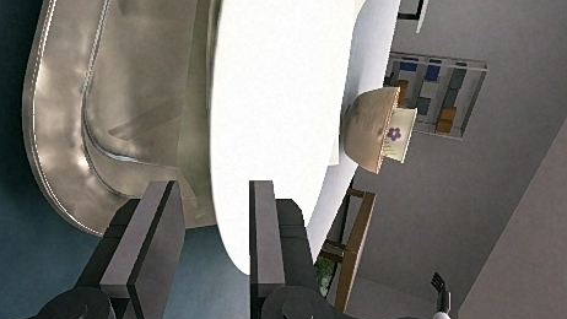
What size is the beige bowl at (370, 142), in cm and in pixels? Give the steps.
Actual size ≈ 9.8 cm
Edges: (356, 163), (375, 89)
Size in pixels = √((375 − 356)² + (163 − 89)²) = 76 px
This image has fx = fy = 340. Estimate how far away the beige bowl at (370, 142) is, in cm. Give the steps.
Distance from the camera = focal length × actual size / size in pixels = 340 × 9.8 / 76 = 43.8 cm
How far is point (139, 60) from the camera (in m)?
0.10
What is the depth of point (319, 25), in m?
0.22
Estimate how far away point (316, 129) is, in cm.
26.0
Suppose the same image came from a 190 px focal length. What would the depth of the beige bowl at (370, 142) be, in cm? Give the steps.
Distance from the camera = focal length × actual size / size in pixels = 190 × 9.8 / 76 = 24.5 cm
